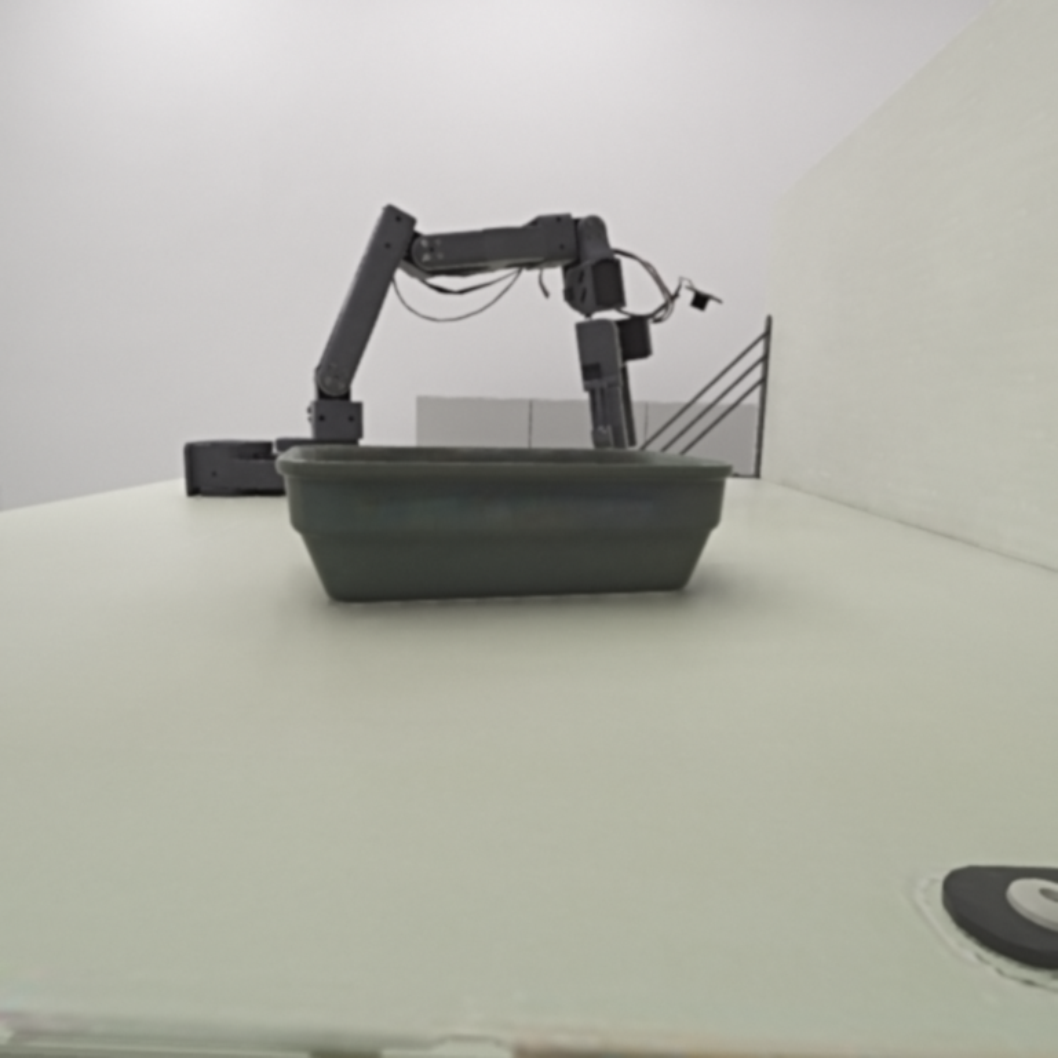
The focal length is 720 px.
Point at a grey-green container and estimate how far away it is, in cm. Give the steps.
Position in the image: (419, 531)
Opposite edges: (291, 524), (718, 524)
Apparent size = 718 - 291 = 427 px
Actual size: about 15.3 cm
Distance = focal length * actual size / apparent size = 720 * 15.3 / 427 = 25.8 cm
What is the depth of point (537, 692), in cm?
17.9
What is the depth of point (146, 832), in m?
0.117
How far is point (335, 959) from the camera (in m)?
0.091
